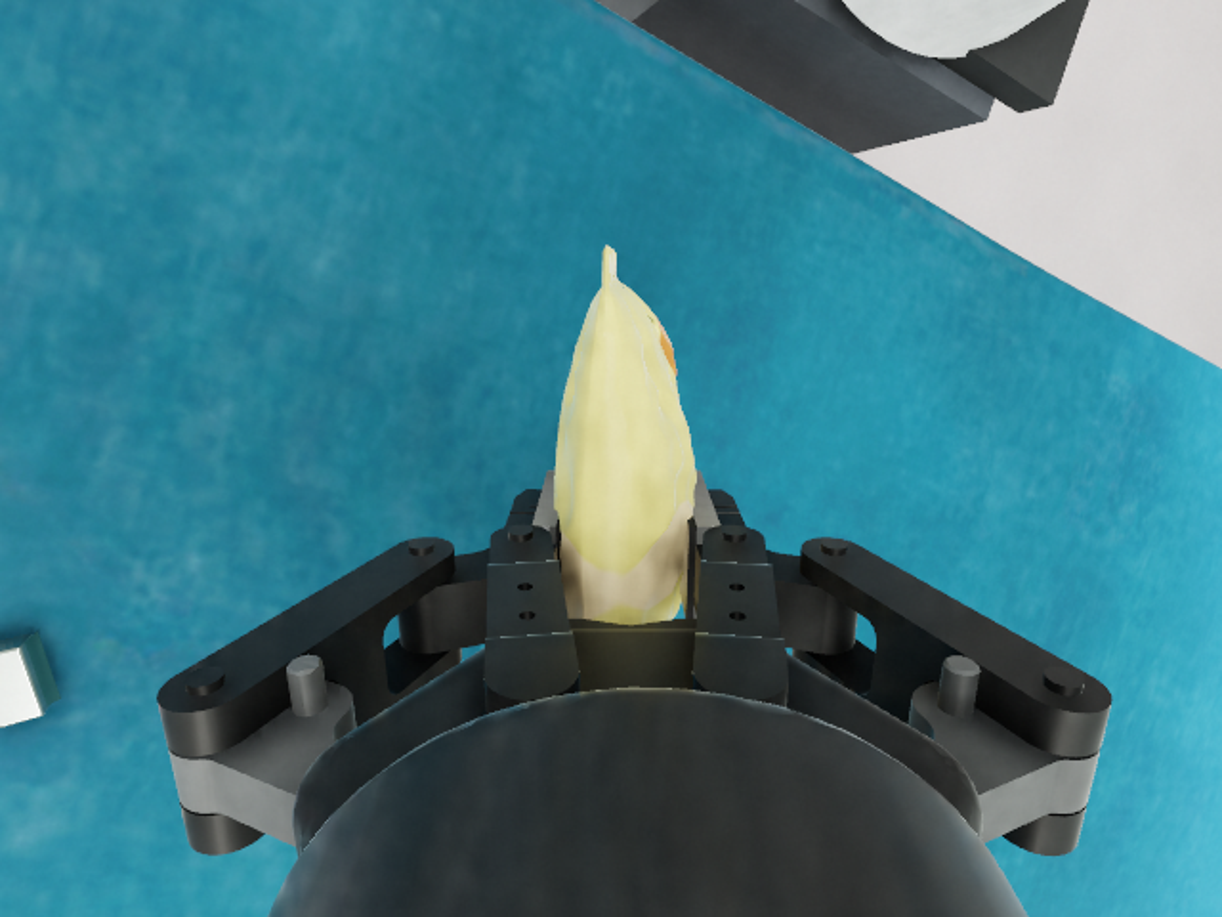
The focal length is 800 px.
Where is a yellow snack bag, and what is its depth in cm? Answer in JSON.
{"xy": [617, 411], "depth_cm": 14.3}
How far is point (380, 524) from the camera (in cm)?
27.6
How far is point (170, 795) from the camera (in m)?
0.266
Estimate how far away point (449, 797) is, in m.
0.061
